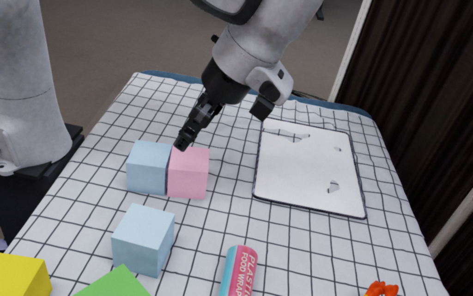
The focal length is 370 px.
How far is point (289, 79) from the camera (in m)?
0.549
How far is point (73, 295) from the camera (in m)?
0.438
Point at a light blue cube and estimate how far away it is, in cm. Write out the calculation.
Position in the image: (154, 166)
Opposite edges: (144, 193), (150, 141)
Size in pixels = sqrt((150 - 144)^2 + (193 - 141)^2) = 52 px
Real size ≈ 9.7 cm
Distance = focal length * real size / size in pixels = 370 * 9.7 / 52 = 69.0 cm
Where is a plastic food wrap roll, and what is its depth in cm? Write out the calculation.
Position in the image: (233, 286)
Opposite edges: (223, 268), (254, 274)
Size in pixels = sqrt((254 - 223)^2 + (274 - 268)^2) = 32 px
Real size ≈ 4.7 cm
Distance = focal length * real size / size in pixels = 370 * 4.7 / 32 = 54.3 cm
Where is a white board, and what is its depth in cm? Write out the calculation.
Position in the image: (291, 183)
Opposite edges: (256, 157), (358, 177)
Size in pixels = sqrt((358 - 256)^2 + (177 - 157)^2) = 104 px
Real size ≈ 23.1 cm
Distance = focal length * real size / size in pixels = 370 * 23.1 / 104 = 82.2 cm
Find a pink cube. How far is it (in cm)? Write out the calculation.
Position in the image: (182, 170)
Opposite edges: (185, 198), (190, 146)
Size in pixels = sqrt((190 - 185)^2 + (198 - 146)^2) = 52 px
Real size ≈ 9.8 cm
Distance = focal length * real size / size in pixels = 370 * 9.8 / 52 = 69.7 cm
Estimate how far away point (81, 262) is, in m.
0.551
